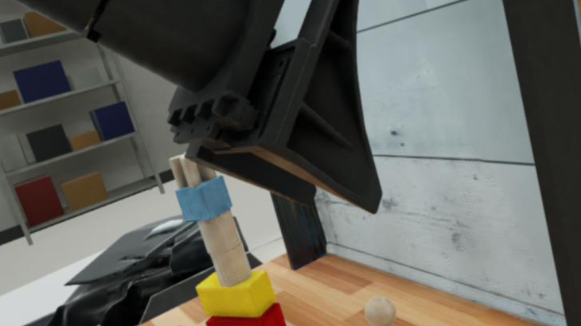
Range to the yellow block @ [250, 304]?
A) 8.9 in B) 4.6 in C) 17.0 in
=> C) 17.0 in
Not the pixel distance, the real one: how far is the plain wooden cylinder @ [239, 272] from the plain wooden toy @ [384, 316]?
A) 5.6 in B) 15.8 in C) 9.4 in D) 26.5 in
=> A) 5.6 in
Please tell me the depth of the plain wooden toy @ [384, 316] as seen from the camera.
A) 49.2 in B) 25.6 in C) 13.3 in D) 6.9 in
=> C) 13.3 in
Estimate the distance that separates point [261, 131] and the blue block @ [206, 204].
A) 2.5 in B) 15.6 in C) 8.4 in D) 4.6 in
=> C) 8.4 in
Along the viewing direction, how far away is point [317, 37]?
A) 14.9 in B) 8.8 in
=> B) 8.8 in
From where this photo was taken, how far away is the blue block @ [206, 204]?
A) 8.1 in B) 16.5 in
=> B) 16.5 in
